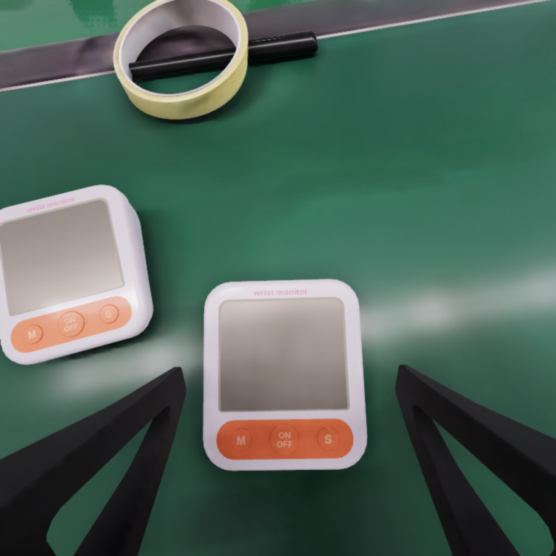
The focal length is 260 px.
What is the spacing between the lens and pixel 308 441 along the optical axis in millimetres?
109

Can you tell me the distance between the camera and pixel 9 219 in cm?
13.0

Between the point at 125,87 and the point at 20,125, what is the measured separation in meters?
0.085

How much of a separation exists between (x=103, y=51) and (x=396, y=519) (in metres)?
0.349

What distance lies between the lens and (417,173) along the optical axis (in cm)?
16.6

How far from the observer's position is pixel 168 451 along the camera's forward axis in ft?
0.315

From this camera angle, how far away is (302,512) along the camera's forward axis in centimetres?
12.2

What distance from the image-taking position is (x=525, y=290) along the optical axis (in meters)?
0.145

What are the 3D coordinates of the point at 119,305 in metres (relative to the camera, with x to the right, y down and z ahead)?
(-0.075, 0.013, 0.125)

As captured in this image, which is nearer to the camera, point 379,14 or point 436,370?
point 436,370

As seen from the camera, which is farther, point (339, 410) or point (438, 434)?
point (339, 410)

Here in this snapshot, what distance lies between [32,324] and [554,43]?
1.232ft

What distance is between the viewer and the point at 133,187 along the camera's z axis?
0.169m

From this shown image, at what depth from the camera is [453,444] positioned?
12.7 centimetres

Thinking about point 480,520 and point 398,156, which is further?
point 398,156

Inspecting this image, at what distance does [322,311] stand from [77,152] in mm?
195

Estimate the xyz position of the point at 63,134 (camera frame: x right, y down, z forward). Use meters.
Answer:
(-0.149, -0.100, 0.181)
